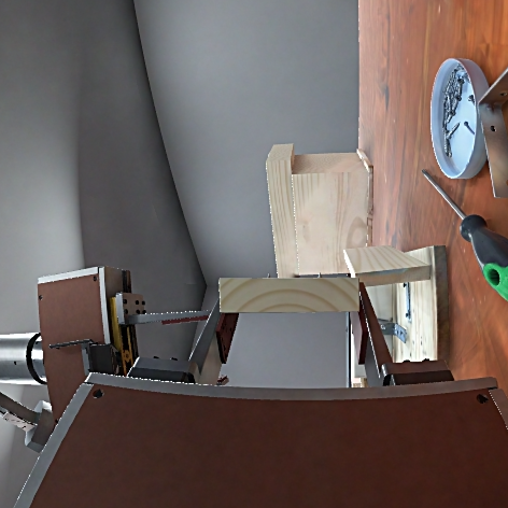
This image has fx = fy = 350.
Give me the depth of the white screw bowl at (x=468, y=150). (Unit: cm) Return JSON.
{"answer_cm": 24.5}

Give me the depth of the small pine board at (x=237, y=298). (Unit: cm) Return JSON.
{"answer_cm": 15.3}

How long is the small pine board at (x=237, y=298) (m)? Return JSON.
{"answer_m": 0.062}

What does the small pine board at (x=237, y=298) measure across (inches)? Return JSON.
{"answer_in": 0.6}

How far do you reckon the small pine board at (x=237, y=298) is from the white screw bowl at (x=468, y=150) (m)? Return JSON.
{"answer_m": 0.207}

